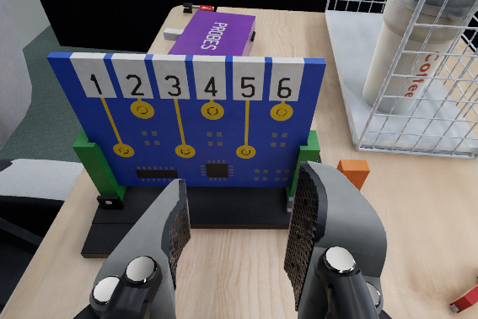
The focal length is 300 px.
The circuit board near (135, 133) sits six inches from the gripper's fingertips.
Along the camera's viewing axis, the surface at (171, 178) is eleven inches out.
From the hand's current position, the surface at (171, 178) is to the left.
